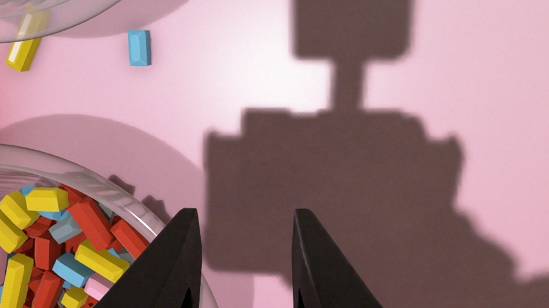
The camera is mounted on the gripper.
Question: Where along the depth axis is the spot at x=39, y=203, counting from the camera?
Answer: 17.7 cm

Question: How far back from the lens is the spot at x=318, y=251?
Answer: 6.6 cm

Question: nearer the camera? the spot at x=63, y=232 or the spot at x=297, y=214
Answer: The spot at x=297, y=214

Question: Distance of the spot at x=18, y=284 from camera < 47 cm?
Answer: Yes

Question: From the camera, how far is the spot at x=65, y=225?
Answer: 17.8 cm

Question: Please tell me the depth of the spot at x=0, y=284 as seen from the camera.
Answer: 19.9 cm

